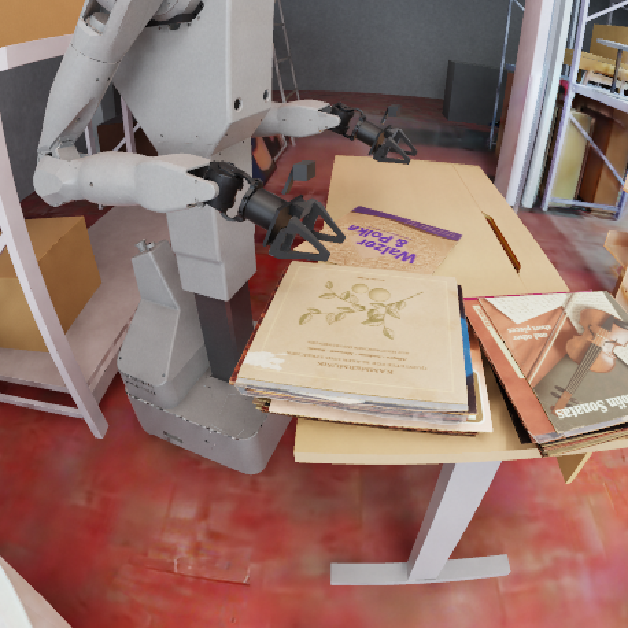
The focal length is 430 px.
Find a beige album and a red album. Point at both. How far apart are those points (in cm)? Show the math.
Beige album: pixel (409, 346), depth ≈ 64.1 cm
Red album: pixel (505, 369), depth ≈ 62.8 cm
Gap in the image plane ≈ 14.9 cm
Depth gap = 64.1 - 62.8 = 1.3 cm
Straight-line distance = √(gap in the image plane² + depth gap²) = √(14.9² + 1.3²) = 15.0 cm
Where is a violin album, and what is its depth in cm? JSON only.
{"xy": [571, 359], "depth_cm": 64.8}
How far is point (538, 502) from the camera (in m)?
1.271
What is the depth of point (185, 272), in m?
1.056
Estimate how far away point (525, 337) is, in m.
0.687
